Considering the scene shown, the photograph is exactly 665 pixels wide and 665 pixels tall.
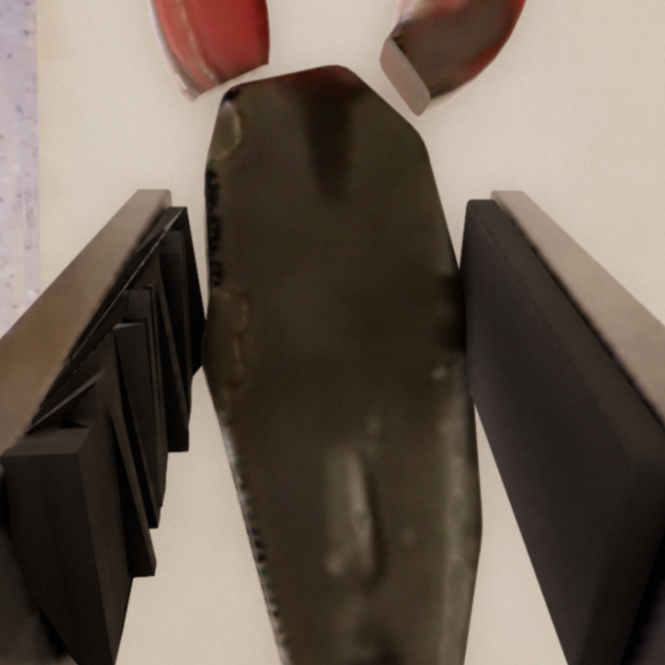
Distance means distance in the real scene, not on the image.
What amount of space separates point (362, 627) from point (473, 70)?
64 mm

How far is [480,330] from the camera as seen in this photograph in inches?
2.87

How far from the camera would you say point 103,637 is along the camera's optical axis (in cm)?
4.5

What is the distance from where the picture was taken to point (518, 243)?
0.067 metres

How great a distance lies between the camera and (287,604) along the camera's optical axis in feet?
0.242

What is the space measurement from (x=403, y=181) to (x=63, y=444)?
0.052 meters

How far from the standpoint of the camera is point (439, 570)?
77 millimetres

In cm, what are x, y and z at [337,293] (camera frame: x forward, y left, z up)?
(7.7, -0.1, 0.4)

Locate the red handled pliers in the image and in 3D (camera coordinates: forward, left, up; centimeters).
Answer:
[343,510], at (7.6, -0.1, -2.0)

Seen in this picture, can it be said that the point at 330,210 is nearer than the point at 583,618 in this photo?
No

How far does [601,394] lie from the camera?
4.4 centimetres

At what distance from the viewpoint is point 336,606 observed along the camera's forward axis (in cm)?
7.5

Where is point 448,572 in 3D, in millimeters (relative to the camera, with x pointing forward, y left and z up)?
(78, -13, -27)

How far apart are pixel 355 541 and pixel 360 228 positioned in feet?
0.114

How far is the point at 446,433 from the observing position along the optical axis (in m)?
0.078
